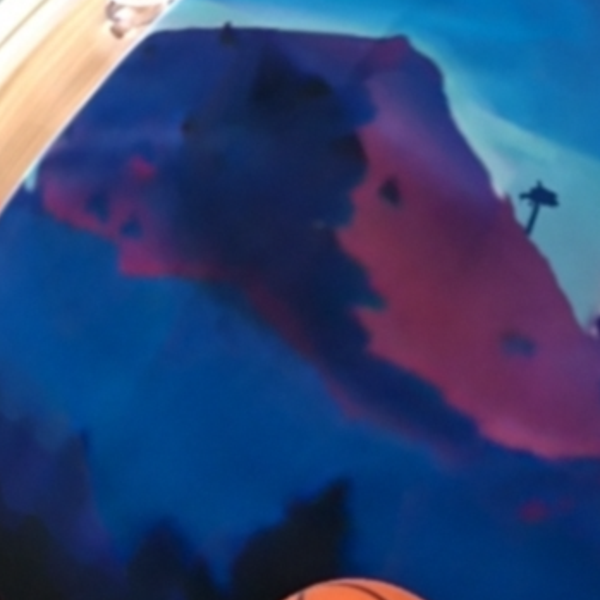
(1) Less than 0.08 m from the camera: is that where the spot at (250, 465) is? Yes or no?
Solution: no
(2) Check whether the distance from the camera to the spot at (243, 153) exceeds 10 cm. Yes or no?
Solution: yes
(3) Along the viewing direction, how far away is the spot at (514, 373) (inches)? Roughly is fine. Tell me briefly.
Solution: The spot at (514, 373) has a depth from the camera of 7 in.
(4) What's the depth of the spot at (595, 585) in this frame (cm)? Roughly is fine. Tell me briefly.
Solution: The spot at (595, 585) is at a depth of 14 cm.
